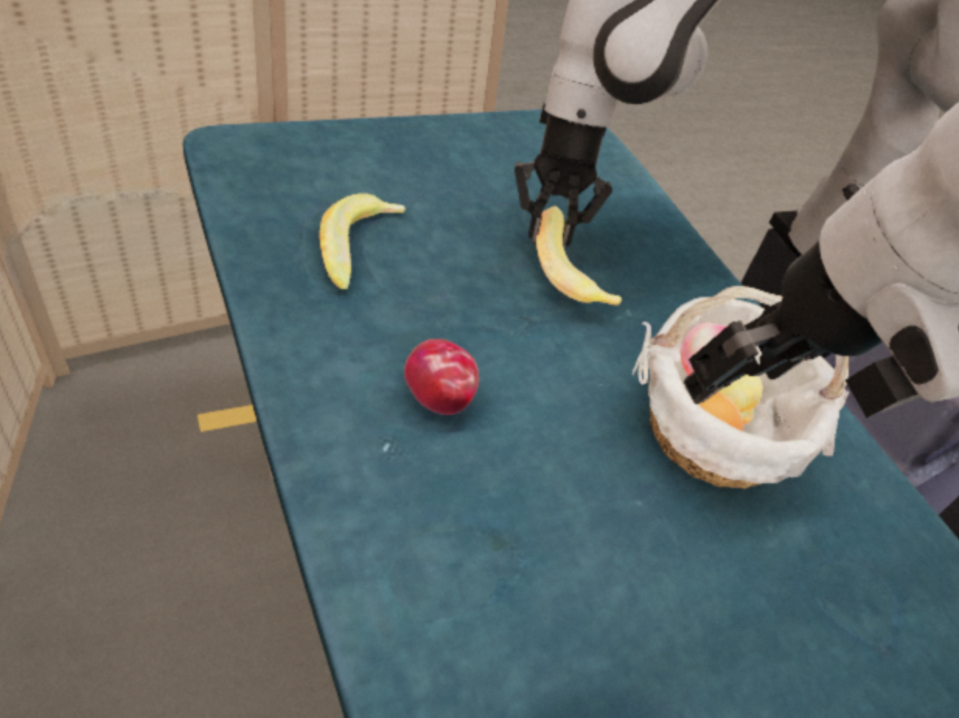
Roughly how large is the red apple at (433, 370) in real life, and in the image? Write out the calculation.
Actual size ≈ 8.5 cm
Edges: (409, 354), (474, 397)
Size in pixels = √((474 − 409)² + (397 − 354)²) = 78 px
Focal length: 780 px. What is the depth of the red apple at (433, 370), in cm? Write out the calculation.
Distance = focal length × actual size / size in pixels = 780 × 8.5 / 78 = 85.0 cm
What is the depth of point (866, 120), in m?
1.108
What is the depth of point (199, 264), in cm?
165.4
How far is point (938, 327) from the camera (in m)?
0.425
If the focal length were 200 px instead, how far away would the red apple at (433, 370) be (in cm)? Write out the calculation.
Distance = focal length × actual size / size in pixels = 200 × 8.5 / 78 = 21.8 cm
